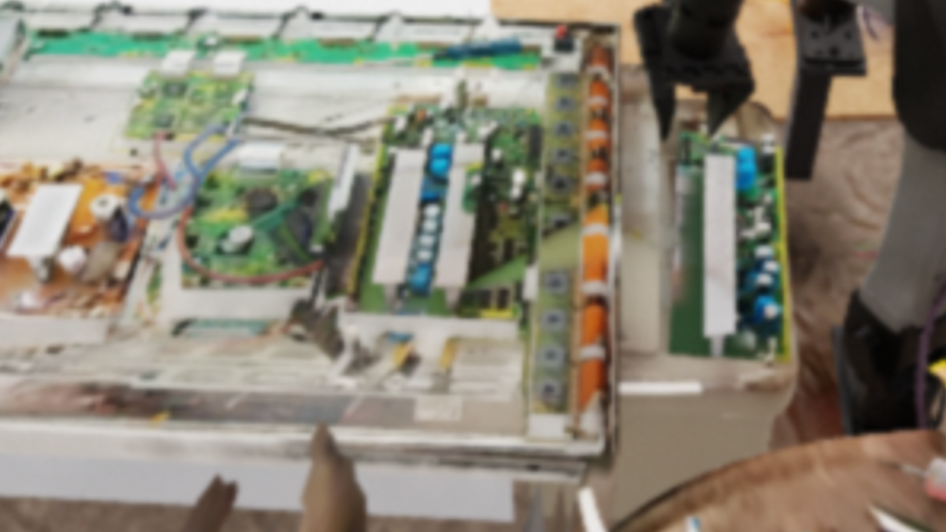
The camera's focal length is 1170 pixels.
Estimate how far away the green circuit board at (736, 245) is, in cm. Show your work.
Real size: about 11.7 cm
Edge pixels: (672, 245), (786, 245)
Size in pixels = 786 - 672 = 114 px
Distance = focal length * real size / size in pixels = 1170 * 11.7 / 114 = 120.1 cm
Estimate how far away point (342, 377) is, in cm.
107.0
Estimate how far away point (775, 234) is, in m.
1.22
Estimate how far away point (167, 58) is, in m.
1.35
